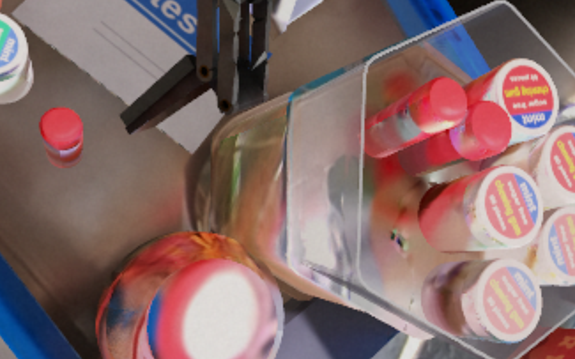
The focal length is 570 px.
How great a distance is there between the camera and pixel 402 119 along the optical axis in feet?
1.104

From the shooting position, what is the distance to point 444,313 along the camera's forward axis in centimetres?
35.5

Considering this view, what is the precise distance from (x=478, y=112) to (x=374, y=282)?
132 millimetres

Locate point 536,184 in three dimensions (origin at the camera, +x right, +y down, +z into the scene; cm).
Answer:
(16.2, 0.3, 36.1)

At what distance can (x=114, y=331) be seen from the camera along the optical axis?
424 mm

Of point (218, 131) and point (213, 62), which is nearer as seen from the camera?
point (213, 62)

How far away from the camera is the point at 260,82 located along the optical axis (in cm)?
29.4

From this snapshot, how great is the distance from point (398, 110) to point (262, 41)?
0.323 feet

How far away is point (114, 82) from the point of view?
20.95 inches

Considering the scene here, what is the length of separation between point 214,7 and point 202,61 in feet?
0.082

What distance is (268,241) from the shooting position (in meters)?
0.423

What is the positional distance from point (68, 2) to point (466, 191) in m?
0.394

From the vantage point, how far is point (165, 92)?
0.982 feet

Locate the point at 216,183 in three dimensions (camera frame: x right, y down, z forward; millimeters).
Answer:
(-66, 4, 541)

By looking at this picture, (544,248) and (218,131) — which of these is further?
(218,131)

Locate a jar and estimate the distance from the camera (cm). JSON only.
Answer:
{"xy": [121, 351], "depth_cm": 42.0}

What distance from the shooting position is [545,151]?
1.160 feet

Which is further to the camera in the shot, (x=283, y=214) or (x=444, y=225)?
(x=283, y=214)
